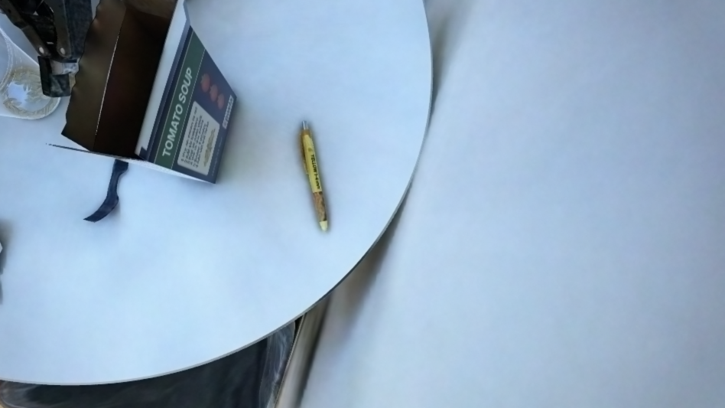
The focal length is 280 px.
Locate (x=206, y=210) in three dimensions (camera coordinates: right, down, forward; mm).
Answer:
(-182, 7, 320)

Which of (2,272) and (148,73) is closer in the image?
(148,73)

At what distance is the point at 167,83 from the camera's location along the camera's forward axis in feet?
0.628

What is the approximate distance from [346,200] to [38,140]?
13.43 inches

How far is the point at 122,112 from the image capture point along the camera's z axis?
21.4cm

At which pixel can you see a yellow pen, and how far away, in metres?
(316,187), 0.332 metres

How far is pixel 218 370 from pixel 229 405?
0.132 meters

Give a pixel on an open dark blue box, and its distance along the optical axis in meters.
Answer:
(150, 89), 0.241 meters

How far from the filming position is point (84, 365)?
0.955 feet

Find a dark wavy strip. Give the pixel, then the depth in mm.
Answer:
(122, 167), 305 mm

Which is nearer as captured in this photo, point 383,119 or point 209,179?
point 209,179

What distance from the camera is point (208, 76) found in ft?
0.829

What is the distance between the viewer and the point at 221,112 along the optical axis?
297 millimetres

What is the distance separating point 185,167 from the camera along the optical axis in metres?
0.248

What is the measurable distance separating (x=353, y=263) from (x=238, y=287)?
0.138 meters

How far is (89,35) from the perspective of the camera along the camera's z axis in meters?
0.176

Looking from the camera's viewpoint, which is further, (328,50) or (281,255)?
(328,50)

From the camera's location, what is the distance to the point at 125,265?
303 mm

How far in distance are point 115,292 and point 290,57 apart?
336 millimetres

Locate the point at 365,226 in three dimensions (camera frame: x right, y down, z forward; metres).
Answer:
(0.003, 0.029, 0.353)
